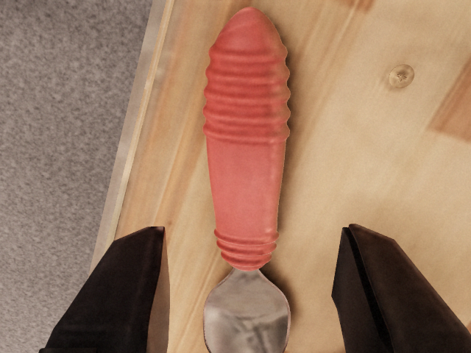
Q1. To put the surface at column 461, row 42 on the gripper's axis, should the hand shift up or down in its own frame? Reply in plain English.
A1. Go up.

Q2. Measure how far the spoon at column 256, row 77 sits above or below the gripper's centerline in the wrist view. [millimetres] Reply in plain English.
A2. Offset is 37 millimetres up.

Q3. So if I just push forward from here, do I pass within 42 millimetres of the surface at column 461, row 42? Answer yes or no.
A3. no

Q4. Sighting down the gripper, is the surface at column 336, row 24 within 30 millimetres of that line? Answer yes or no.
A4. no

